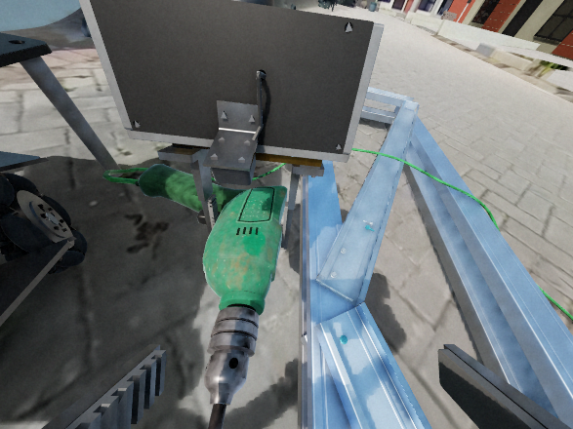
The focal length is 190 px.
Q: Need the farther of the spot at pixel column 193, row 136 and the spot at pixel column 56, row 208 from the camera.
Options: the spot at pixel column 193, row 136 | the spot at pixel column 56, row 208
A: the spot at pixel column 56, row 208
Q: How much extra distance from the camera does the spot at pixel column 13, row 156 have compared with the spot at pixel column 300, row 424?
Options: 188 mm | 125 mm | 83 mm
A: 83 mm
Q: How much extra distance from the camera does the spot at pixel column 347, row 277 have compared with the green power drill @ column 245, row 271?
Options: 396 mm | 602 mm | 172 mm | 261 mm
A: 172 mm
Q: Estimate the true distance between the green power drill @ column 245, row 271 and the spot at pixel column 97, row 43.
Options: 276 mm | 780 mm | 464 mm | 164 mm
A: 164 mm
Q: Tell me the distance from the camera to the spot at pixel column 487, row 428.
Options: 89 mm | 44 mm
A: 44 mm
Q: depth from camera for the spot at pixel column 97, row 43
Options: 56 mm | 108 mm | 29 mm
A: 108 mm
